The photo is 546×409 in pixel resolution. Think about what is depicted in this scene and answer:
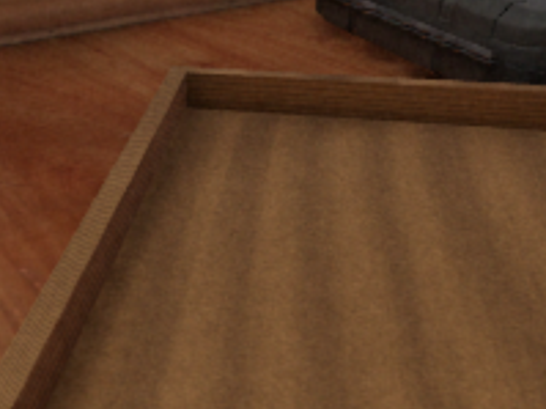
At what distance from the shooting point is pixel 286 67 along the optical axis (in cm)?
47.6

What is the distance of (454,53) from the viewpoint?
1.454 ft

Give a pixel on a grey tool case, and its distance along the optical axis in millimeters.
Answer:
[533, 39], 403 millimeters

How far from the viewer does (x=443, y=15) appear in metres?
0.446

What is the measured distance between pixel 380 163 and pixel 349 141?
2.3 cm

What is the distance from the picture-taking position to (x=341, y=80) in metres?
0.381

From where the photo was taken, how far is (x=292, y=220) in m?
0.298

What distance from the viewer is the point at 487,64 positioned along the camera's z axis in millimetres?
424

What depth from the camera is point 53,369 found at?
0.207 metres

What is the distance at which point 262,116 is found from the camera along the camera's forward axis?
1.264ft

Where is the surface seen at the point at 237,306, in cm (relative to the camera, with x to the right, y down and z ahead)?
(-1.1, 2.9, 25.0)

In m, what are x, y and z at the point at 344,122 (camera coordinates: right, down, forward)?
(0.029, -0.036, 0.384)
